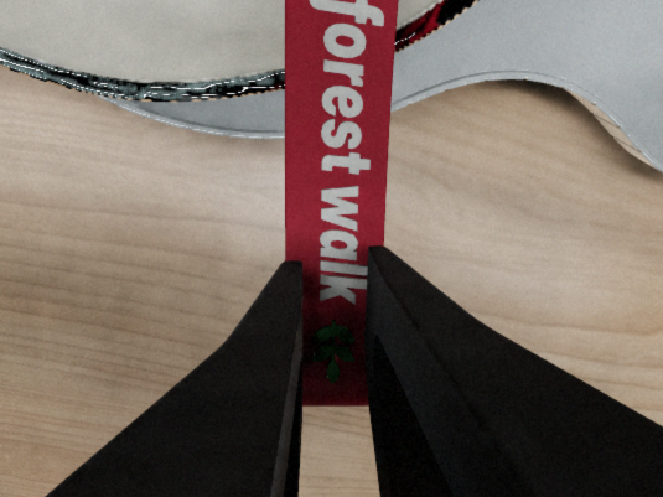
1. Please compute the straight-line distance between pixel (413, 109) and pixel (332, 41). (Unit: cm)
Roughly 9.0 centimeters in a straight line.
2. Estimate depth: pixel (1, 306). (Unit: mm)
189 millimeters from the camera.
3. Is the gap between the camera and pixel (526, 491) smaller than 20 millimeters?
no
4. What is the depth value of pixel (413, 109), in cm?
Pixel (413, 109) sits about 16.3 centimeters away.
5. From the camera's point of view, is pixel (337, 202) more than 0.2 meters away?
no
